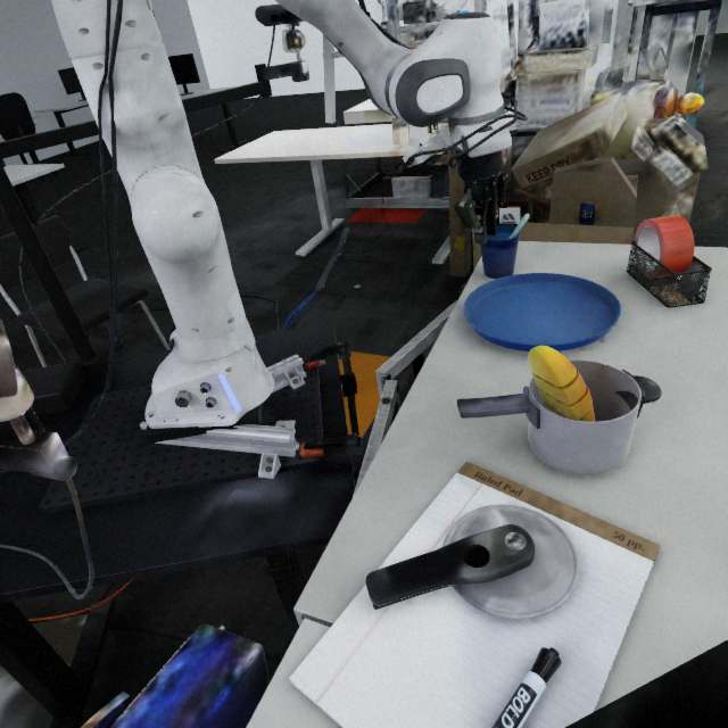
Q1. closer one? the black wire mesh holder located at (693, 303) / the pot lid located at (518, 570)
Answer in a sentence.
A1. It's the pot lid.

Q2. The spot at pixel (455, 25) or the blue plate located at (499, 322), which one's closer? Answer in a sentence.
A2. The spot at pixel (455, 25) is closer.

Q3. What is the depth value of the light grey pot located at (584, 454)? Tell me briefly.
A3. Close to 592 mm.

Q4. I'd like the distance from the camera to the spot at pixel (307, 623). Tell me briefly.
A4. About 514 mm from the camera.

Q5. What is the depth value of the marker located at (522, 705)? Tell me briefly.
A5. Around 412 mm.

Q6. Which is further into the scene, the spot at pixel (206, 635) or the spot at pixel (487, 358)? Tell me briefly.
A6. The spot at pixel (487, 358), by depth.

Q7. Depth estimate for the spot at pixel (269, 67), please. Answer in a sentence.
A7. That's 1184 mm.

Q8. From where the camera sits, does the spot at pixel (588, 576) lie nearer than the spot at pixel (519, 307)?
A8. yes

